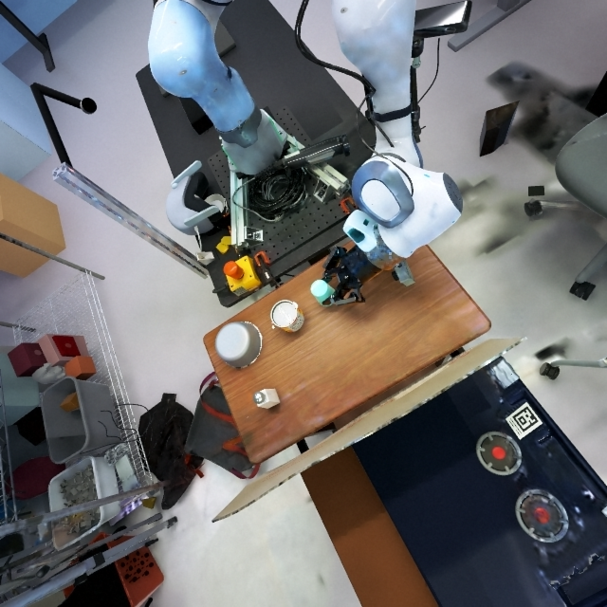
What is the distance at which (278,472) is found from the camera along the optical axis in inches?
26.81

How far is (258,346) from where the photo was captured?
0.809 m

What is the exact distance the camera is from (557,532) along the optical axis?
24.77 inches

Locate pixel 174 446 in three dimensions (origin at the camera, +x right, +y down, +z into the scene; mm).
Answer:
(-624, 693, 1614)

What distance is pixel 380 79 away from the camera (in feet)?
1.719

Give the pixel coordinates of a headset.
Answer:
(189, 216)

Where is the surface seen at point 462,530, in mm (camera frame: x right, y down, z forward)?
(322, 461, 675)

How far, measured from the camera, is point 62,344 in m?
1.660

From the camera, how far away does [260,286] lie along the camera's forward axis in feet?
2.841

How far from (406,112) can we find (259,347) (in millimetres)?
572

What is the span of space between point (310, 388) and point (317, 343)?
10.2 centimetres

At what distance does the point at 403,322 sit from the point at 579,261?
1099 millimetres

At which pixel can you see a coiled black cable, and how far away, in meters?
(263, 209), 0.893 meters

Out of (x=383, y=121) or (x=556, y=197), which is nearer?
(x=383, y=121)

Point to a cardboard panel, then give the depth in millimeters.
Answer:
[381, 419], 579 millimeters

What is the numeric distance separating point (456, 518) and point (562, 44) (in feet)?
7.155

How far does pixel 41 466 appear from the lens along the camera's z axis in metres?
1.540

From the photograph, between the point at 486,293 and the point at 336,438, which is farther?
the point at 486,293

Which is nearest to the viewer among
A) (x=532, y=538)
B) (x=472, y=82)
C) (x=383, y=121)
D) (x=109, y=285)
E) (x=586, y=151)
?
(x=383, y=121)

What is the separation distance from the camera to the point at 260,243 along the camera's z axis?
2.955 ft
